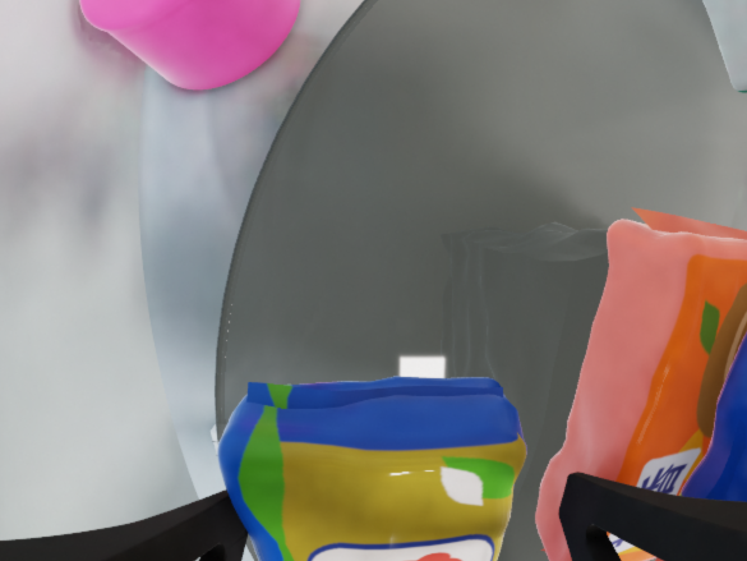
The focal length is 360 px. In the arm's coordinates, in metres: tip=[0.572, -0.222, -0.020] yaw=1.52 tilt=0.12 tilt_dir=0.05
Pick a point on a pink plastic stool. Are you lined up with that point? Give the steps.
Pink plastic stool: pixel (196, 0)
Spot straight below the gripper: (402, 454)
Gap right in the picture ≈ -0.202 m
Gap up in the picture ≈ 0.296 m
Picture right, in the arm's axes = (cos(yaw), sin(yaw)) = (cos(1.52), sin(1.52)) = (0.051, 0.999)
Picture up, in the arm's axes = (-sin(yaw), cos(yaw)) = (-0.999, 0.051)
Move = gap right × picture right + gap up × picture up = -0.202 × (0.051, 0.999) + 0.296 × (-0.999, 0.051) = (-0.306, -0.187) m
New position = tip + move = (0.572, -0.222) + (-0.306, -0.187) = (0.266, -0.409) m
Length of the move = √((-0.306)² + (-0.187)²) = 0.359 m
Lined up (within 0.02 m)? 0.359 ≥ 0.02, so no
